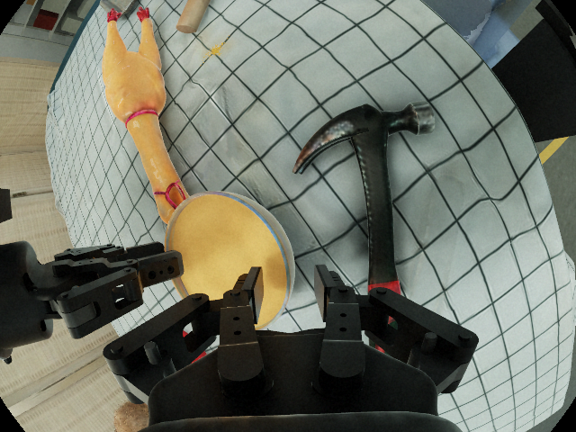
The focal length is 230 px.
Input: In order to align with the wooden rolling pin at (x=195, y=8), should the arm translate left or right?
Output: left
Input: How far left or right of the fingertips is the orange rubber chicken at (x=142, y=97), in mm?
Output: 154 mm to the left
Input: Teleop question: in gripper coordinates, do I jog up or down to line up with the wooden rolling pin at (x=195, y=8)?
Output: up
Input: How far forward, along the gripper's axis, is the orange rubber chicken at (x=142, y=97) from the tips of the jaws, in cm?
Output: approximately 7 cm
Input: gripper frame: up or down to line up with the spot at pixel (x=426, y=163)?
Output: up
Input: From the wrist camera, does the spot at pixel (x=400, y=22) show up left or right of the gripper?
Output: right
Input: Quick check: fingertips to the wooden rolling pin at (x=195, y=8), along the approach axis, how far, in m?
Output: approximately 0.07 m
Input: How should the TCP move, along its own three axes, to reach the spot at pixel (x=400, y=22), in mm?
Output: 95 mm to the right, 207 mm up and 19 mm forward
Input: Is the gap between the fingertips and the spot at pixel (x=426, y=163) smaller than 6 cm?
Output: no
